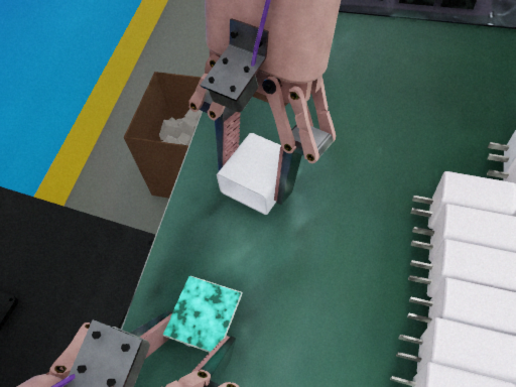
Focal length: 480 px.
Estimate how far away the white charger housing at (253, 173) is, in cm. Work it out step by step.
Physical size: about 5.7 cm
Opposite edges: (239, 201), (270, 141)
Apparent size = sqrt((270 - 239)^2 + (201 - 141)^2) = 68 px
Depth = focal length * physical size / apparent size = 480 * 5.7 / 68 = 40.2 cm
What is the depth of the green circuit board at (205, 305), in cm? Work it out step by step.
Physical size: about 4.8 cm
Opposite edges: (190, 346), (214, 283)
Apparent size = sqrt((214 - 190)^2 + (346 - 283)^2) = 67 px
Depth = focal length * physical size / apparent size = 480 * 4.8 / 67 = 34.4 cm
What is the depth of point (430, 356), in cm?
30.0
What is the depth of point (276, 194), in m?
0.388
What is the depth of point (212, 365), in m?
0.296
